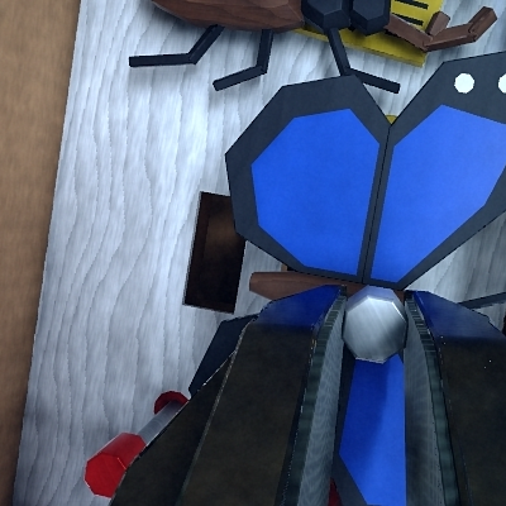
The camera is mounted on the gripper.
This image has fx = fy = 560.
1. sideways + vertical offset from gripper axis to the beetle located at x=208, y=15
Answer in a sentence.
The horizontal and vertical correction to target the beetle located at x=208, y=15 is 41 mm left and 35 mm up.
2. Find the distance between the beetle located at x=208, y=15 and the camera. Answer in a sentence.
In this image, the depth of the beetle located at x=208, y=15 is roughly 128 mm.
